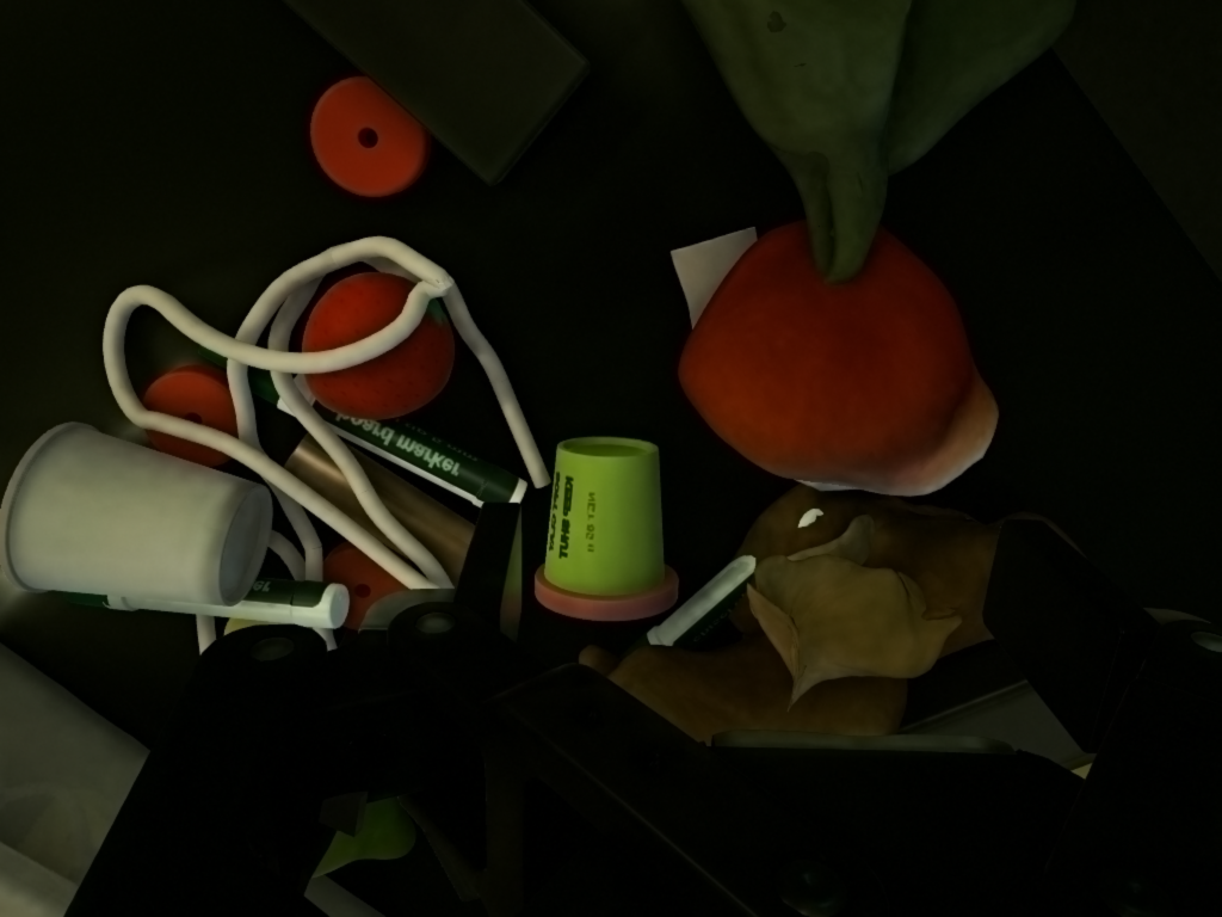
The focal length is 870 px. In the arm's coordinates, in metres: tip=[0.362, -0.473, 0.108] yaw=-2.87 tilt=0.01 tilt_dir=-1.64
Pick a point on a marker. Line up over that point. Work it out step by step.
Marker: at (679, 628)
Spot straight below the gripper: (686, 372)
Offset right in the image ≈ 0.007 m
Offset up in the image ≈ -0.108 m
Image right, in the arm's axes = (cos(yaw), sin(yaw)) = (cos(-2.87), sin(-2.87)) = (-0.963, -0.268)
Image up, in the arm's axes = (-sin(yaw), cos(yaw)) = (0.268, -0.963)
Move = offset right × image right + offset up × image up = 0.007 × (-0.963, -0.268) + (-0.108) × (0.268, -0.963) = (-0.036, 0.102) m
Goal = tip + move = (0.362, -0.473) + (-0.036, 0.102) = (0.326, -0.371) m
Distance to move = √((-0.036)² + 0.102²) = 0.108 m
Lined up to begin with (within 0.02 m)? 0.108 ≥ 0.02, so no
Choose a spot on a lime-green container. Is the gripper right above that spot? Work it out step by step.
Lime-green container: at (587, 487)
Spot straight below the gripper: (686, 372)
Offset right in the image ≈ -0.030 m
Offset up in the image ≈ -0.041 m
Image right, in the arm's axes = (cos(yaw), sin(yaw)) = (cos(-2.87), sin(-2.87)) = (-0.963, -0.268)
Image up, in the arm's axes = (-sin(yaw), cos(yaw)) = (0.268, -0.963)
Move = offset right × image right + offset up × image up = -0.030 × (-0.963, -0.268) + (-0.041) × (0.268, -0.963) = (0.018, 0.048) m
Goal = tip + move = (0.362, -0.473) + (0.018, 0.048) = (0.380, -0.425) m
Distance to move = √(0.018² + 0.048²) = 0.051 m
Lined up (within 0.02 m)? 0.051 ≥ 0.02, so no
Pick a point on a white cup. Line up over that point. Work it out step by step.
White cup: at (63, 525)
Spot straight below the gripper: (686, 372)
Offset right in the image ≈ -0.194 m
Offset up in the image ≈ -0.051 m
Image right, in the arm's axes = (cos(yaw), sin(yaw)) = (cos(-2.87), sin(-2.87)) = (-0.963, -0.268)
Image up, in the arm's axes = (-sin(yaw), cos(yaw)) = (0.268, -0.963)
Move = offset right × image right + offset up × image up = -0.194 × (-0.963, -0.268) + (-0.051) × (0.268, -0.963) = (0.173, 0.101) m
Goal = tip + move = (0.362, -0.473) + (0.173, 0.101) = (0.535, -0.372) m
Distance to move = √(0.173² + 0.101²) = 0.200 m
Lined up to begin with (within 0.02 m)? 0.200 ≥ 0.02, so no
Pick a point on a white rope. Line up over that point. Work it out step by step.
White rope: at (287, 486)
Spot straight below the gripper: (686, 372)
Offset right in the image ≈ -0.131 m
Offset up in the image ≈ -0.046 m
Image right, in the arm's axes = (cos(yaw), sin(yaw)) = (cos(-2.87), sin(-2.87)) = (-0.963, -0.268)
Image up, in the arm's axes = (-sin(yaw), cos(yaw)) = (0.268, -0.963)
Move = offset right × image right + offset up × image up = -0.131 × (-0.963, -0.268) + (-0.046) × (0.268, -0.963) = (0.114, 0.079) m
Goal = tip + move = (0.362, -0.473) + (0.114, 0.079) = (0.476, -0.394) m
Distance to move = √(0.114² + 0.079²) = 0.139 m
Lined up to begin with (within 0.02 m)? 0.139 ≥ 0.02, so no
